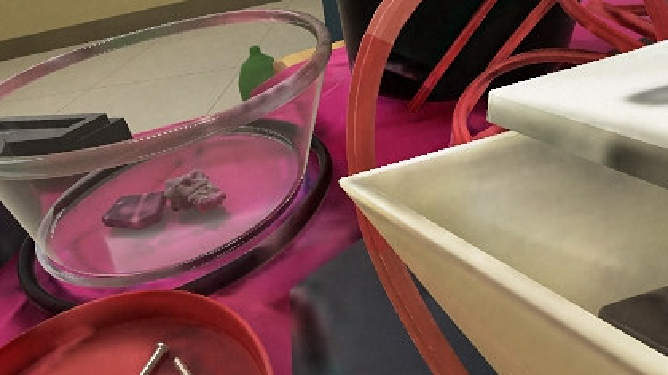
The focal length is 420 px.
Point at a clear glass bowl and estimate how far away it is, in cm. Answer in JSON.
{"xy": [163, 157], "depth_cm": 12.4}
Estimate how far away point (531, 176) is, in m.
0.065
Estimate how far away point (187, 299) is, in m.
0.140
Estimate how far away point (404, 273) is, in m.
0.072
